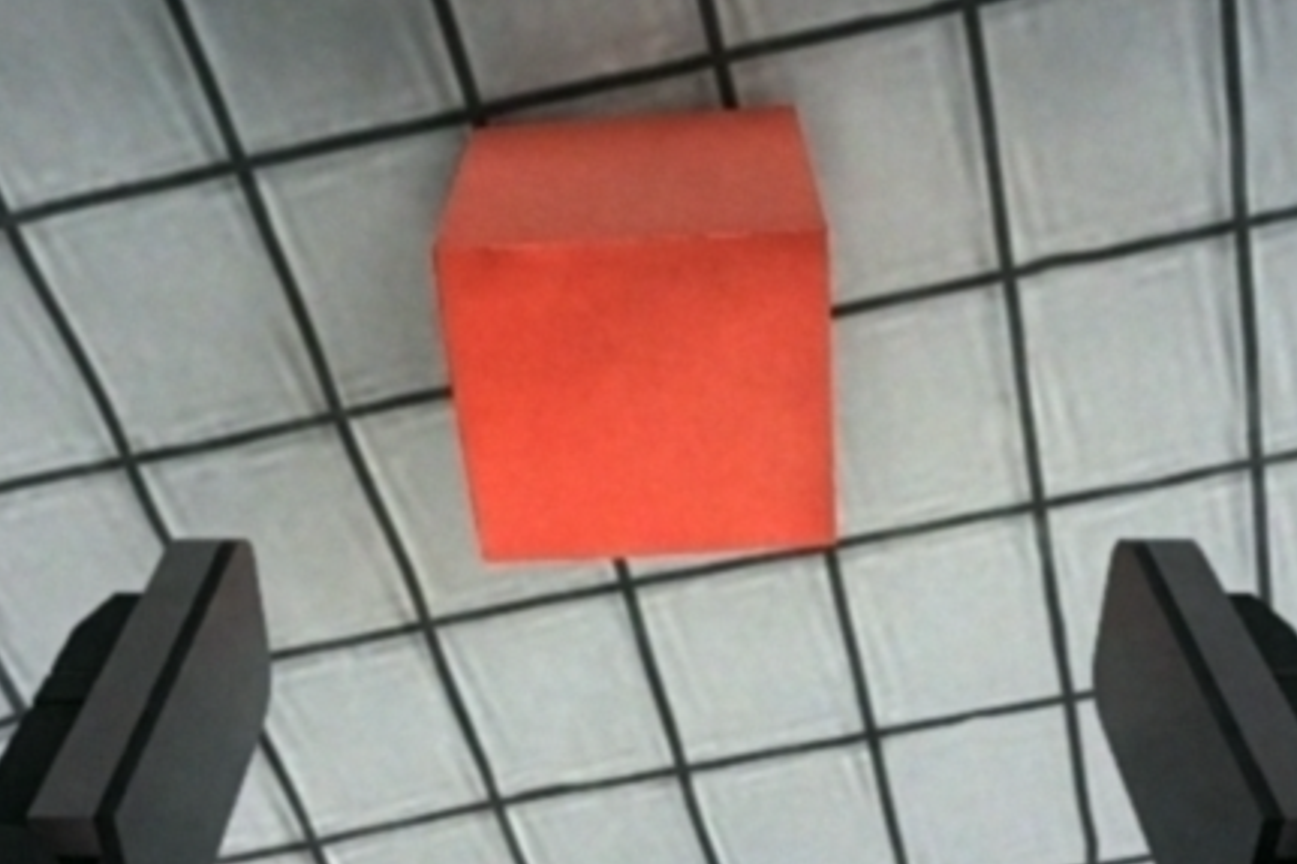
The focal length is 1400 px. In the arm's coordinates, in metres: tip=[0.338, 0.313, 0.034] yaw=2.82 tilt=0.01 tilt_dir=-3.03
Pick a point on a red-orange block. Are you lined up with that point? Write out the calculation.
Red-orange block: pixel (651, 311)
Going straight down, the gripper lands at: (676, 378)
Gap right in the picture ≈ -0.003 m
Gap up in the picture ≈ 0.010 m
Picture right, in the arm's axes = (cos(yaw), sin(yaw)) = (cos(2.82), sin(2.82)) = (-0.949, 0.316)
Picture up, in the arm's axes = (-sin(yaw), cos(yaw)) = (-0.316, -0.949)
Move = gap right × picture right + gap up × picture up = -0.003 × (-0.949, 0.316) + 0.010 × (-0.316, -0.949) = (0.000, -0.010) m
New position = tip + move = (0.338, 0.313) + (0.000, -0.010) = (0.338, 0.303) m
Length of the move = √(0.000² + (-0.010)²) = 0.010 m
Lined up (within 0.02 m)? 0.010 < 0.02, so yes
